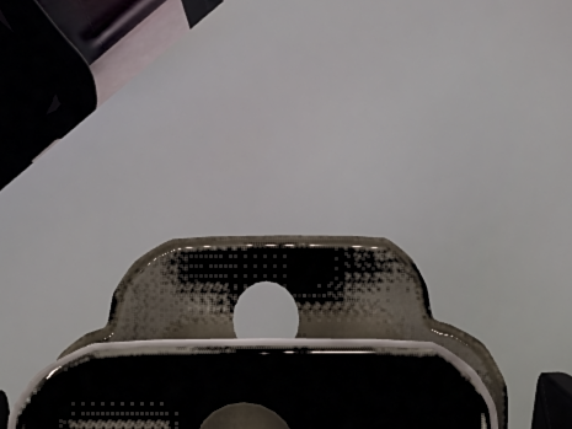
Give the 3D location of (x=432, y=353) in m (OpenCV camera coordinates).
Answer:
(0.011, 0.011, 0.075)

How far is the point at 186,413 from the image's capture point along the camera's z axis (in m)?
0.077

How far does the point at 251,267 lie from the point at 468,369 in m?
0.049

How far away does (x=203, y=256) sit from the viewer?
120mm

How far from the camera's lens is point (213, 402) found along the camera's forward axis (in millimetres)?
76

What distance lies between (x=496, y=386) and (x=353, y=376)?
48 mm

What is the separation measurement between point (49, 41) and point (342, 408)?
3.844 ft

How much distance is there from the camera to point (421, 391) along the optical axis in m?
0.076

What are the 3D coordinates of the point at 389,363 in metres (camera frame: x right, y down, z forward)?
(0.008, 0.012, 0.075)

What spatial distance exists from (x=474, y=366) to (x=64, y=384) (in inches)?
2.32

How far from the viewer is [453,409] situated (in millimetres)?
76

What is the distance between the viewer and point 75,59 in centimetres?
122.0

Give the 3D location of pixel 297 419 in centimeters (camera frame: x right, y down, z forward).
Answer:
(0.1, 1.6, 7.7)

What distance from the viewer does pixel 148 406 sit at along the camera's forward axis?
7.7cm

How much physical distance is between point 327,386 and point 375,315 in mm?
45

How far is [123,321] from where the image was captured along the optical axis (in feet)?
0.393

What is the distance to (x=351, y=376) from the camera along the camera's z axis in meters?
0.075
